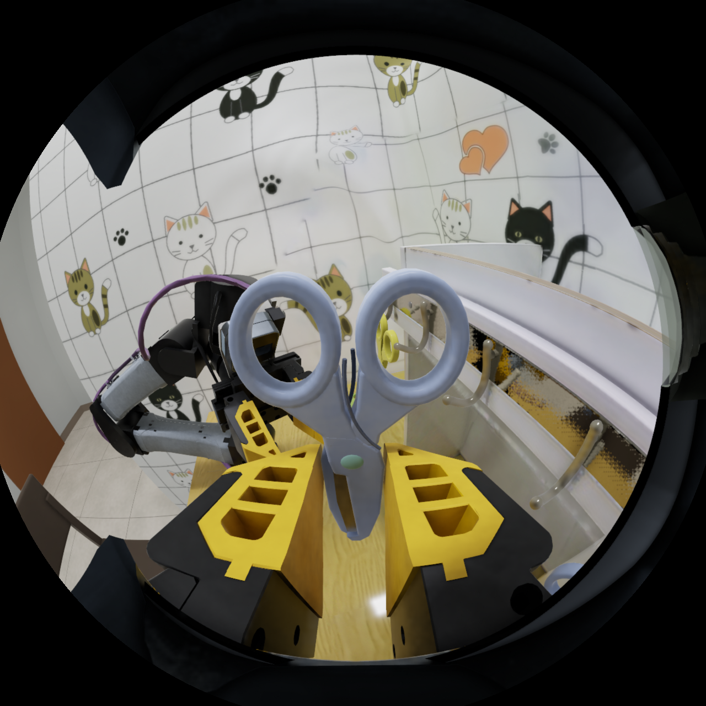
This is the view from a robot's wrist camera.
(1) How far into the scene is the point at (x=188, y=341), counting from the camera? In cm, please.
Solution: 26.7 cm
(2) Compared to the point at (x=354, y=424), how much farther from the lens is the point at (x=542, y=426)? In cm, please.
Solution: 3.1 cm
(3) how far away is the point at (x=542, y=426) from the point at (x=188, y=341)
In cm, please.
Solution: 34.6 cm
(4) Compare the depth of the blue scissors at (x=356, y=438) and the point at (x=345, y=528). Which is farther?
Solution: the point at (x=345, y=528)
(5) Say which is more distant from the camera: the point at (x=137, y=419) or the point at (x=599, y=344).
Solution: the point at (x=137, y=419)
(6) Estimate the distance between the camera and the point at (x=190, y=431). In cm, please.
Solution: 34.7 cm
